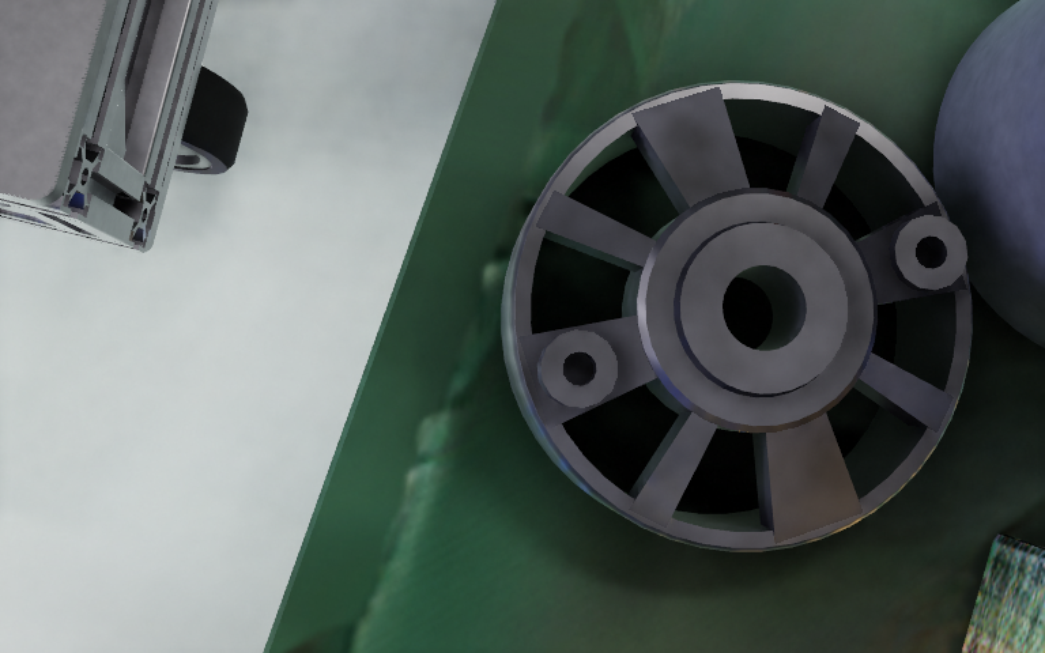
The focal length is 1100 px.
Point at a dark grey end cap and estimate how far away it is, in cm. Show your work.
Pixel: (558, 365)
Edges: (540, 195), (941, 436)
Span in the image = sqrt((941 - 540)^2 + (436 - 195)^2) = 468 px
Actual span ≈ 7.3 cm
Depth = focal length * actual span / span in the image = 1100 * 7.3 / 468 = 17.2 cm
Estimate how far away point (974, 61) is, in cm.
19.1
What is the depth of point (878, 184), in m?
0.184
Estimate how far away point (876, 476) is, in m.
0.175
